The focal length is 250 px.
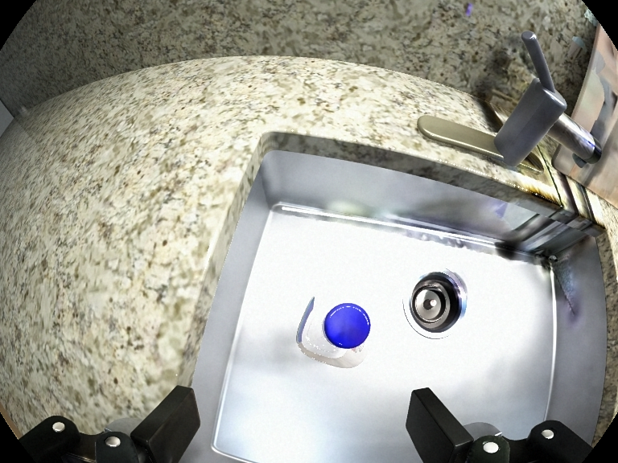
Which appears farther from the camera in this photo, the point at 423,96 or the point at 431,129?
the point at 423,96

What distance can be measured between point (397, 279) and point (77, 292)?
1.318 feet

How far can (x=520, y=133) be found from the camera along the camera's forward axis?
0.178m

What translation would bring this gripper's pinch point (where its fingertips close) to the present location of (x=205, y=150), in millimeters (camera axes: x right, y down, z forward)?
(-103, -155, 136)

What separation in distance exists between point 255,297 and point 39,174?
0.451 m

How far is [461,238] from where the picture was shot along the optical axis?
367 millimetres

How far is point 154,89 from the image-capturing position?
0.291 metres

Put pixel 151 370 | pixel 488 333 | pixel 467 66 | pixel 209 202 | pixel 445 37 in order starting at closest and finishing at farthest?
pixel 151 370, pixel 209 202, pixel 445 37, pixel 467 66, pixel 488 333

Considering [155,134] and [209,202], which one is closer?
[209,202]

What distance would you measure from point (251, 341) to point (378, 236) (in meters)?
0.242

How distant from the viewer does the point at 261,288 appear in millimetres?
337

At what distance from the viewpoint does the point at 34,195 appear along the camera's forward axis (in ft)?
0.703

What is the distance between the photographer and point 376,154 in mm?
239

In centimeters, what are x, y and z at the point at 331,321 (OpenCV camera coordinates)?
(1.4, 5.7, 14.7)

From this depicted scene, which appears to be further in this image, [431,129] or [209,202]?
[431,129]

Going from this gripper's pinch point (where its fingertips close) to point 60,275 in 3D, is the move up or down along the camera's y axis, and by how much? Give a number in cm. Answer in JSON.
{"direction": "up", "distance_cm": 2.6}

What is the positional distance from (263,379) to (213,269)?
0.630 ft

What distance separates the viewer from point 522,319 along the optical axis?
0.303 m

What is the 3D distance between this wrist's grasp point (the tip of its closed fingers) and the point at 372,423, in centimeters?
26.5

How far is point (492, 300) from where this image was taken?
12.75 inches

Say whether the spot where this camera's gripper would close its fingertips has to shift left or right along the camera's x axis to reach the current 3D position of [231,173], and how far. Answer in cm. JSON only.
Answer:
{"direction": "left", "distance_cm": 6.8}

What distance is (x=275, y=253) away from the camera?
35.9 cm

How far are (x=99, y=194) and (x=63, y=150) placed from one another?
0.204 meters

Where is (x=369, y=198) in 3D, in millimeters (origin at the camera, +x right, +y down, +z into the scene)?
(86, -47, 338)

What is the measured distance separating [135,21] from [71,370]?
0.515 m

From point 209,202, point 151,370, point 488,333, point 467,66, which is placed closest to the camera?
point 151,370

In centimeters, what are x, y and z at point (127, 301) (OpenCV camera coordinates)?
(-15.1, 5.9, 16.1)
